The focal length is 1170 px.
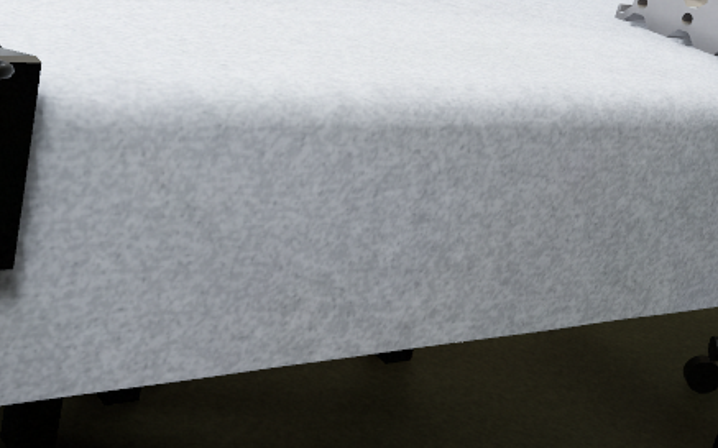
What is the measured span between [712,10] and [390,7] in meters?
0.113

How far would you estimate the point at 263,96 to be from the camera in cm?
24.3

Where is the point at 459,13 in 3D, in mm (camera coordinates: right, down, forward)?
(31, -65, 363)

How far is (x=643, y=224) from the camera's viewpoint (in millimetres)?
337

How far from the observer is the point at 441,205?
28.6 cm

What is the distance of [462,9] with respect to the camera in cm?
37.2

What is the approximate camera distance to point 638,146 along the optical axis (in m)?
0.321

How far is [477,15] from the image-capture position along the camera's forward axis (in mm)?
367

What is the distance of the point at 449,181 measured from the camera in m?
0.284

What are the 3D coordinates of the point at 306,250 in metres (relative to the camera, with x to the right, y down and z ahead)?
(-0.012, 0.006, 0.266)

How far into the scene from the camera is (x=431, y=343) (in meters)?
0.305

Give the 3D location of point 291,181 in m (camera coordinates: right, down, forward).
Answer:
(-0.015, -0.009, 0.254)

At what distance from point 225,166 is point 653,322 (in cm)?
199.4

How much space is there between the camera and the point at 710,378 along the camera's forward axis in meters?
1.912
